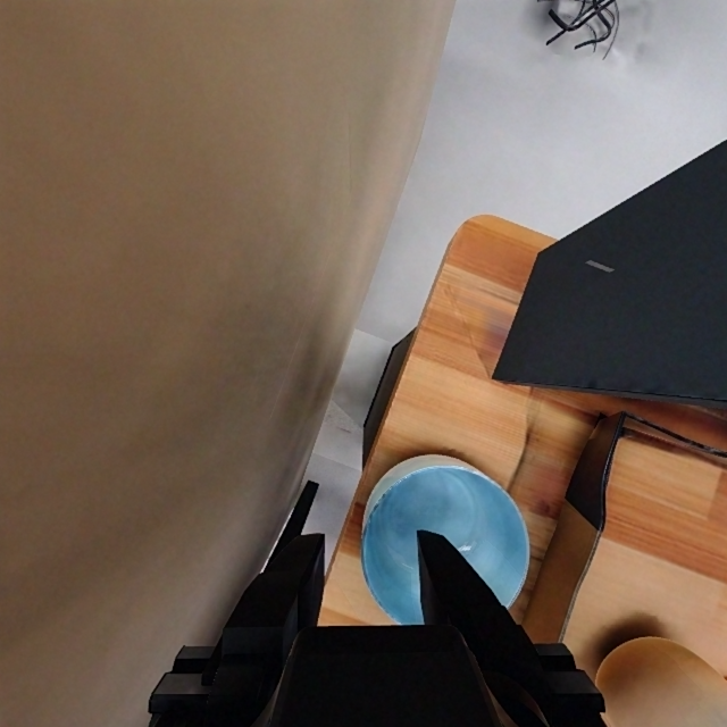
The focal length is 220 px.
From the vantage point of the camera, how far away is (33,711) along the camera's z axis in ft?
0.215

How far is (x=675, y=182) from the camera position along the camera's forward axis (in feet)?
0.248

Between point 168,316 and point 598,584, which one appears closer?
point 168,316

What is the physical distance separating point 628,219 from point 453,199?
0.764m

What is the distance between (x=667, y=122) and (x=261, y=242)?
1.359 meters

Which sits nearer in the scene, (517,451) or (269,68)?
(269,68)

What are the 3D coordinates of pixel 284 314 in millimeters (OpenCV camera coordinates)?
(-51, -32, 144)

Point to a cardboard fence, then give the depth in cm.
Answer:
(550, 619), 11.0 cm

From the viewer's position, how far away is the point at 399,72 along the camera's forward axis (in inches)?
8.43

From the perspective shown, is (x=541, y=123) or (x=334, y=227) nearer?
(x=334, y=227)

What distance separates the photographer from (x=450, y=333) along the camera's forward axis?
13.1 centimetres

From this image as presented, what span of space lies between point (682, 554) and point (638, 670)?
66 mm

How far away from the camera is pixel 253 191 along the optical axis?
82 mm

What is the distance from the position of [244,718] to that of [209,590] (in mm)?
202

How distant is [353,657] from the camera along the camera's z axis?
33 millimetres

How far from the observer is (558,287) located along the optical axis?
10.8cm

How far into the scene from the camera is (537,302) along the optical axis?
118 mm

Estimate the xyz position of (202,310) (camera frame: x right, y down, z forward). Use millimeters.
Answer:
(-55, -18, 77)
